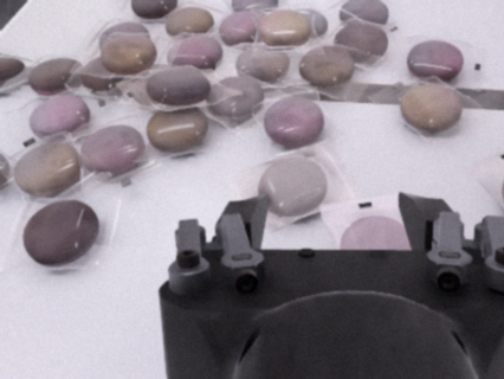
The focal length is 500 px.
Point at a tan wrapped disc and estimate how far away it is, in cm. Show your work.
Location: (50, 168)
Edges: (7, 175), (82, 160)
Span in pixels = √((82 - 7)² + (175 - 160)²) = 76 px
Real span ≈ 5.3 cm
Distance = focal length · real span / span in pixels = 500 · 5.3 / 76 = 34.9 cm
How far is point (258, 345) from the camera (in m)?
0.091
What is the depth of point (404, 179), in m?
0.352
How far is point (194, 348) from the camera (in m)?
0.114
